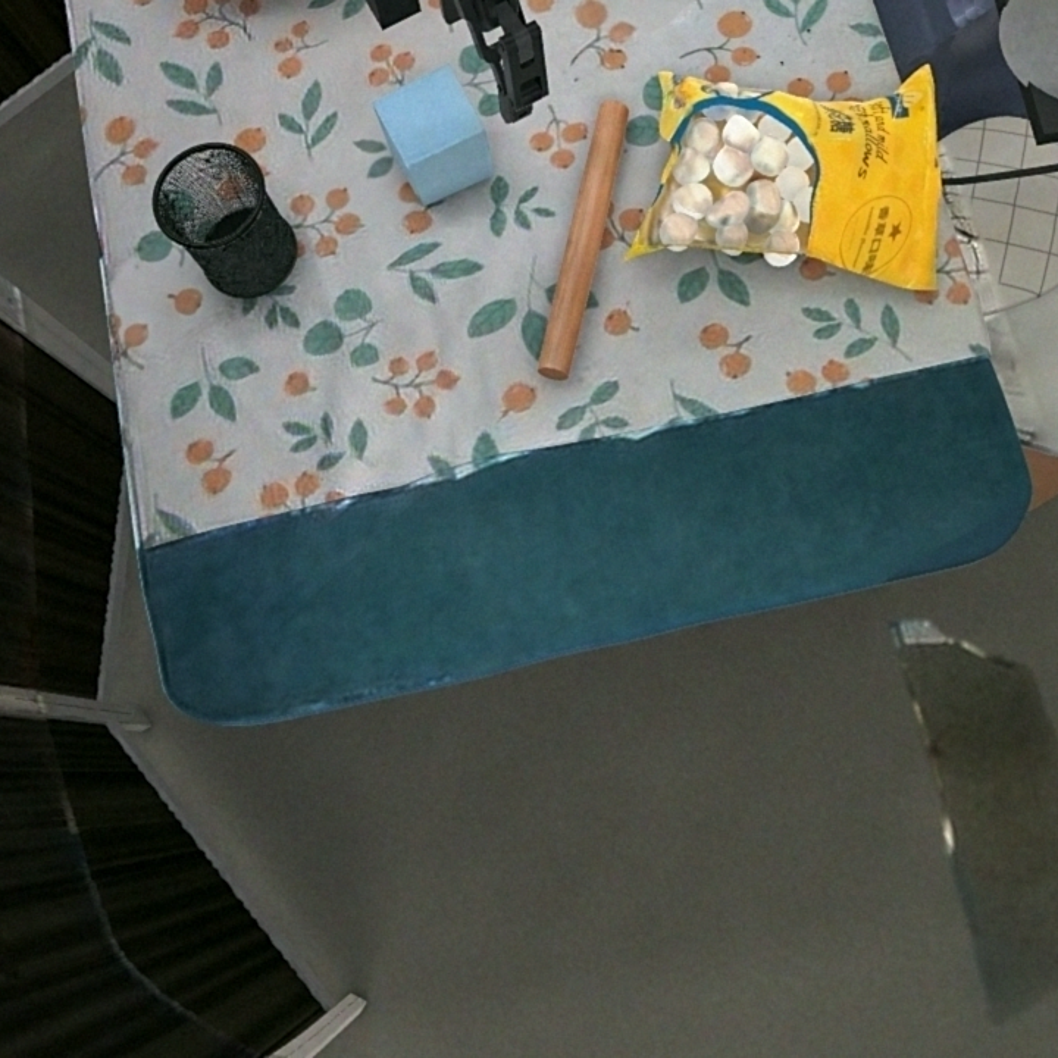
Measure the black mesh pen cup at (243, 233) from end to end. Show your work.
Actual size ≈ 12.8 cm
Edges: (173, 158), (286, 278)
Size in pixels = √((286 - 173)² + (278 - 158)²) = 165 px
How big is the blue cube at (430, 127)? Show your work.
Actual size ≈ 9.4 cm
Edges: (408, 82), (462, 189)
Size in pixels = √((462 - 408)² + (189 - 82)²) = 120 px
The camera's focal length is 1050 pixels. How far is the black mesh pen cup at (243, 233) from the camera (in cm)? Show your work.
Depth = focal length · actual size / size in pixels = 1050 · 12.8 / 165 = 81.5 cm
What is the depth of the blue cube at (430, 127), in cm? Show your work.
Depth = focal length · actual size / size in pixels = 1050 · 9.4 / 120 = 82.2 cm
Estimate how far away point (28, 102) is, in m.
1.72
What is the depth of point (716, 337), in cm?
84.9
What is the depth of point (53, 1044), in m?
0.86
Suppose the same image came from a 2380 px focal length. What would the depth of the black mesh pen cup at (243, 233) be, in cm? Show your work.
Depth = focal length · actual size / size in pixels = 2380 · 12.8 / 165 = 184.6 cm
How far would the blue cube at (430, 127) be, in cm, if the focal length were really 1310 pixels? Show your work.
Depth = focal length · actual size / size in pixels = 1310 · 9.4 / 120 = 102.6 cm
